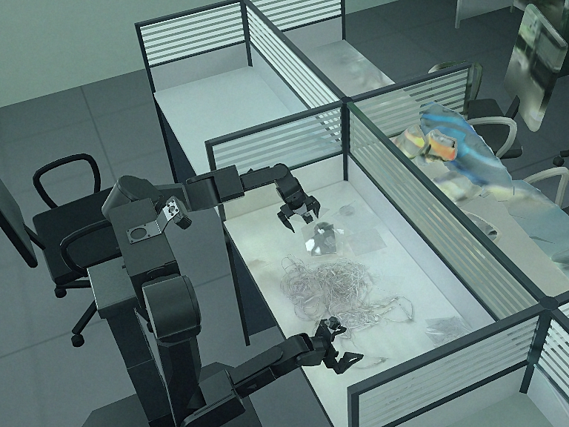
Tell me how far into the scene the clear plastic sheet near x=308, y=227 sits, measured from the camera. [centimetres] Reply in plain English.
Around 220 cm.
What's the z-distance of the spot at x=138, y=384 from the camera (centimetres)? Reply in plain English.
I'd estimate 177 cm.
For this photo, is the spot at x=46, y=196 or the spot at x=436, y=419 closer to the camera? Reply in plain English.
Going with the spot at x=436, y=419.
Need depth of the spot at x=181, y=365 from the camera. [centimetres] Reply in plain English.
The depth is 149 cm.
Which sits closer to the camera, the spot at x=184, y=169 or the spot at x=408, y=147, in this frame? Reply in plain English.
The spot at x=408, y=147 is closer to the camera.
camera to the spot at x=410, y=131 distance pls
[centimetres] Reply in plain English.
Roughly 234 cm.
